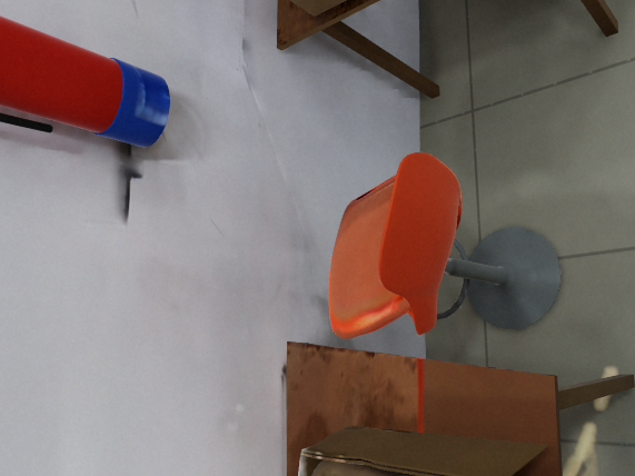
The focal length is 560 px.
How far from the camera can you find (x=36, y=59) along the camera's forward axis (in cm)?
108.8

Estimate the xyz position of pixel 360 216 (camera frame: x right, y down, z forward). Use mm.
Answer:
(113, -51, 1419)

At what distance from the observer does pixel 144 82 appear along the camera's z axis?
1.232m

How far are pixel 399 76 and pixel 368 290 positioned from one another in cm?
102.7

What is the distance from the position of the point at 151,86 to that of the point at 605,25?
4.519ft

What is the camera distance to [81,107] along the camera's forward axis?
1161mm

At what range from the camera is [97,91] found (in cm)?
116.4

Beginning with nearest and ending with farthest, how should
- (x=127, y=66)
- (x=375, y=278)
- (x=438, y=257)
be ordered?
1. (x=438, y=257)
2. (x=127, y=66)
3. (x=375, y=278)

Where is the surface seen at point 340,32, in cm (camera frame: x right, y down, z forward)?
(8.2, -63.1, 181.9)

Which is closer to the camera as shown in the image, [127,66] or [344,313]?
[127,66]

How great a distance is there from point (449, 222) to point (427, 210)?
0.116 m

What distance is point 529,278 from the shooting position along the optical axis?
1.820 m

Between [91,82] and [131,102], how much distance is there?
7.9 centimetres

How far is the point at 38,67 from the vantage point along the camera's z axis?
1.091 m

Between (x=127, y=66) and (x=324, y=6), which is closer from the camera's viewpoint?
(x=127, y=66)

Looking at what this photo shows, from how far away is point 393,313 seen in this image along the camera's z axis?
4.339 ft

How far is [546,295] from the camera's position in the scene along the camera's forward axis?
1791 mm
